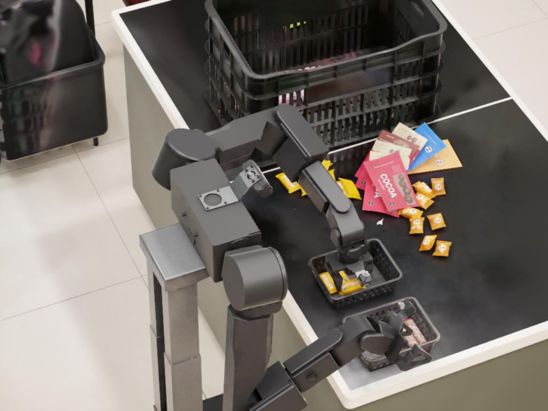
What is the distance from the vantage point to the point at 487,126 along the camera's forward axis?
471.1 cm

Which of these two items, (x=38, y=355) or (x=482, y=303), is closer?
(x=482, y=303)

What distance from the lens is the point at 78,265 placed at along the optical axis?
5427 millimetres

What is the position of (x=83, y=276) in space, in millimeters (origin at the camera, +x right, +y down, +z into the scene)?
(-601, 226, 5393)

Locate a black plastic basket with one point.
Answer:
[339, 302]

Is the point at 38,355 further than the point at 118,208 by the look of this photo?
No

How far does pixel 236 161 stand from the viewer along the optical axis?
402.9cm

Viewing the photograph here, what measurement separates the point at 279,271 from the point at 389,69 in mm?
1065

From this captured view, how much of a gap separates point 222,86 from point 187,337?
0.94 m

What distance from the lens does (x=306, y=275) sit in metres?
4.31

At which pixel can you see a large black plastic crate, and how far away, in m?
(358,71), 4.486 m

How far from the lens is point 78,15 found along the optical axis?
545.0 cm

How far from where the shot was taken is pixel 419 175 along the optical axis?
457.0cm

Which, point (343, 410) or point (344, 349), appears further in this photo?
point (343, 410)

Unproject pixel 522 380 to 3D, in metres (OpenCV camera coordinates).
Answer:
(0.630, 0.443, 4.328)

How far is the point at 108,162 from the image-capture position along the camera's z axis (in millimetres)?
5770

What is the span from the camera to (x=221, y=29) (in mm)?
4496

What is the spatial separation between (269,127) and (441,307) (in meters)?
0.62

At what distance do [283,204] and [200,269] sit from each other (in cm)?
75.1

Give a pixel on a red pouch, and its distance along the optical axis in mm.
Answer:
(390,182), 4476 mm
